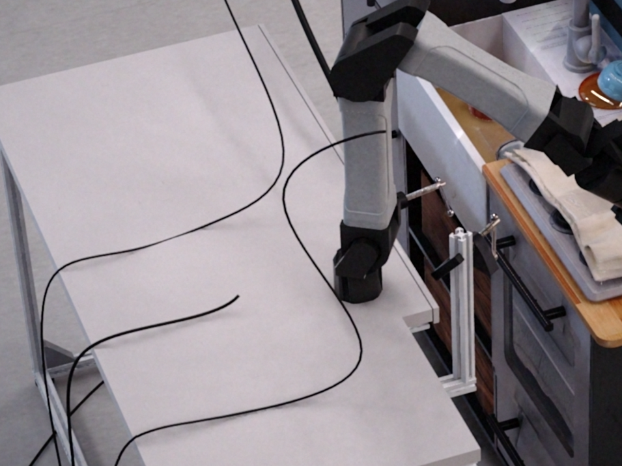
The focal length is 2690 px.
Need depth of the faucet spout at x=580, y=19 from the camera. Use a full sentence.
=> Measured from the camera, the faucet spout at x=580, y=19 is 3.74 m away.
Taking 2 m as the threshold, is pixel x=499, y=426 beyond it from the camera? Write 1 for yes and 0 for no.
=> 1
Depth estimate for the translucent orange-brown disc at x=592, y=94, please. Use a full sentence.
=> From where the picture was taken, the translucent orange-brown disc at x=592, y=94 is about 3.72 m away.
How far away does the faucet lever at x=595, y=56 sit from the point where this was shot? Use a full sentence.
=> The faucet lever at x=595, y=56 sits 3.73 m from the camera.
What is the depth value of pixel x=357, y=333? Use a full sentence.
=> The distance from the camera to pixel x=357, y=333 comes out to 3.20 m.
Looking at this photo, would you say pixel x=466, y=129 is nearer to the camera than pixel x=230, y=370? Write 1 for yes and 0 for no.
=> 0
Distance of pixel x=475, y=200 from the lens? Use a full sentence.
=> Pixel x=475, y=200 has a depth from the camera of 3.69 m.
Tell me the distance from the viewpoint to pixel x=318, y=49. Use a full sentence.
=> The depth of pixel x=318, y=49 is 3.57 m.
